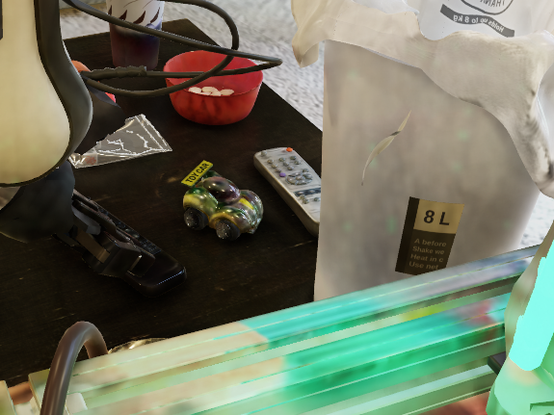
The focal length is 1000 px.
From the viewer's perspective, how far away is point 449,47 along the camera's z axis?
2.124 feet

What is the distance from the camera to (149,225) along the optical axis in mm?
1011

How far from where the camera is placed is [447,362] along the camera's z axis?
383 millimetres

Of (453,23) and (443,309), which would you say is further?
(453,23)

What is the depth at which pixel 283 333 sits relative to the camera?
37.0 centimetres

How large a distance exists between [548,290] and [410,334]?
67mm

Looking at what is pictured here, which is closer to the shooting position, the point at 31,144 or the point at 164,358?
the point at 164,358

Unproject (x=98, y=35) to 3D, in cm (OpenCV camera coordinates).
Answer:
(-24.2, -23.4, 136.1)

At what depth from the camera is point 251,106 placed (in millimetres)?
1195

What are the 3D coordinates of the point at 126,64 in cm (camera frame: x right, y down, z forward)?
(-19.1, -18.2, 127.3)

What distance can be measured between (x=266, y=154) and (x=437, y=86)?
0.435 meters

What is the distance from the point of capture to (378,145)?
0.684 meters

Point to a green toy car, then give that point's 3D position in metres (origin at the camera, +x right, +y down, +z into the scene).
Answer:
[245, 215], at (-0.031, 0.008, 0.986)

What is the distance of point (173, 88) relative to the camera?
69.4 centimetres

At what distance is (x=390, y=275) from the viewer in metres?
0.807

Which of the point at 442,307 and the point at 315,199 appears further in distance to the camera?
the point at 315,199

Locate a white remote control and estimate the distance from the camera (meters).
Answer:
(291,172), 1.070 meters

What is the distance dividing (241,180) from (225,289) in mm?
188

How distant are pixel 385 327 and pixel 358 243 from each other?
431 millimetres
